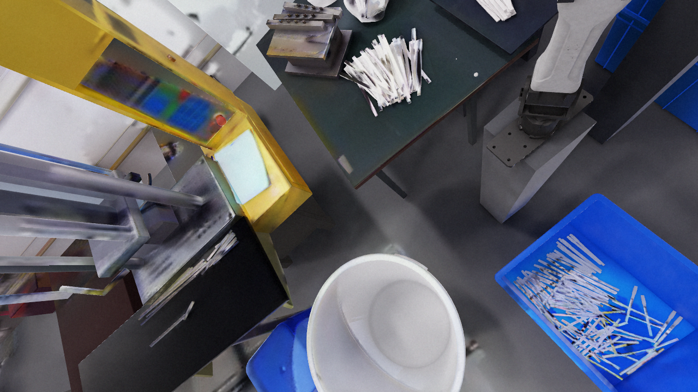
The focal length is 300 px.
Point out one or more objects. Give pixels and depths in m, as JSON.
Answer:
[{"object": "metal bar", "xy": [318, 25], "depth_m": 0.803}, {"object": "white paper", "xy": [247, 171], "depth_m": 1.018}, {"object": "metal mould block", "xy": [318, 47], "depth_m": 0.816}, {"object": "blue crate", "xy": [675, 284], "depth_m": 1.014}, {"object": "yellow machine", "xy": [92, 70], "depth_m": 0.752}]

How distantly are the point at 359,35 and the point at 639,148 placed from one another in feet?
4.350

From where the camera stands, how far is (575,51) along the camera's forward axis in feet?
1.251

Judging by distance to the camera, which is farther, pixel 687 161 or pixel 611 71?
pixel 611 71

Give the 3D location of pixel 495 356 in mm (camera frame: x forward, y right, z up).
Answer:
(1351, 666, -730)

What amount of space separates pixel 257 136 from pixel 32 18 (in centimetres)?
56.1

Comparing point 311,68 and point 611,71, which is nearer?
point 311,68

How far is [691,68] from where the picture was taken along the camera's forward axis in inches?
42.27

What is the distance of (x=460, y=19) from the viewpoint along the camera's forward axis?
720 millimetres

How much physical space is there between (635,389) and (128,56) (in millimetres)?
1965

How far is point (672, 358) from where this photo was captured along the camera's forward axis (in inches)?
42.80

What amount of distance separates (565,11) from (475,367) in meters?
1.483

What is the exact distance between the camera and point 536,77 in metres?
0.469

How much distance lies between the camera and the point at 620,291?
4.020 feet

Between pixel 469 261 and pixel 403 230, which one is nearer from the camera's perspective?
pixel 469 261

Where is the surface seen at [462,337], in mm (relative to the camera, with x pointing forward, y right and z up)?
(883, 335, -419)

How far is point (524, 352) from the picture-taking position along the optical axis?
51.70 inches

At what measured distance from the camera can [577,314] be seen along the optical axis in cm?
126.4
